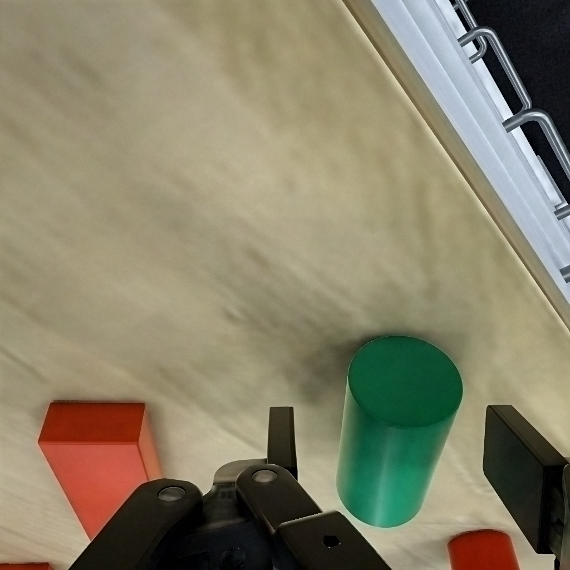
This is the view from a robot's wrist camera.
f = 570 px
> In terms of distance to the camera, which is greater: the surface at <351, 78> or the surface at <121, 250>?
The surface at <121, 250>
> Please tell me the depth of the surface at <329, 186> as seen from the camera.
About 12.3 centimeters
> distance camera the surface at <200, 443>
About 20.0 centimeters
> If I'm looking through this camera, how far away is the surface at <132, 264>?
About 13.8 centimeters
